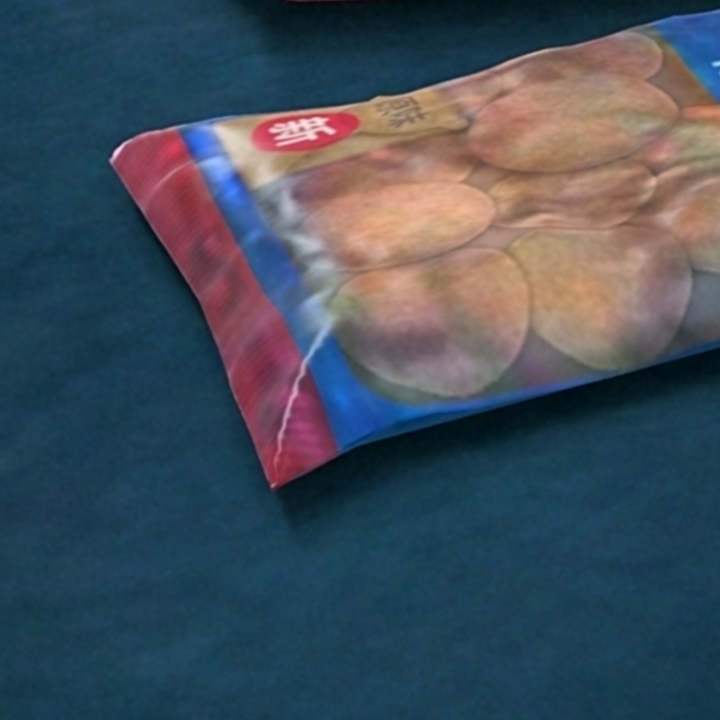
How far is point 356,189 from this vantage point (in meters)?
0.592

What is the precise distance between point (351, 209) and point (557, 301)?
4.6 cm

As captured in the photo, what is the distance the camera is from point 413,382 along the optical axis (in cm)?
54.5

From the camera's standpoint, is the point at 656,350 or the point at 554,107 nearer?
the point at 656,350

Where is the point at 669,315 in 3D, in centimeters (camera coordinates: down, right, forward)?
(-0.6, 4.3, 55.2)

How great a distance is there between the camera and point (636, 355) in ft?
1.802

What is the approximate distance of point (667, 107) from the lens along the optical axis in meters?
0.601

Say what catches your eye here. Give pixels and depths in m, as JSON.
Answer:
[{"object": "blue biscuit bag", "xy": [617, 217], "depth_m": 0.569}]

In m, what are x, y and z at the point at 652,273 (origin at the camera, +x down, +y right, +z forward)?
(-0.012, 0.041, 0.556)

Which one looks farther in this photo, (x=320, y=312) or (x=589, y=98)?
(x=589, y=98)

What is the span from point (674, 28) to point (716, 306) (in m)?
0.087

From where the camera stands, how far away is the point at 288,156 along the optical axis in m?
0.607

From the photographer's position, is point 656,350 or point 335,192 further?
point 335,192

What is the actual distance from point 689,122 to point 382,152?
4.7 cm

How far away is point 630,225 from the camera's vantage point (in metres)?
0.566

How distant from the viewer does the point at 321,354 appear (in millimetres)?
549

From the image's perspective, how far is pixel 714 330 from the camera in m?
0.551

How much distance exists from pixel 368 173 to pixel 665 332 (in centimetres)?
6.6
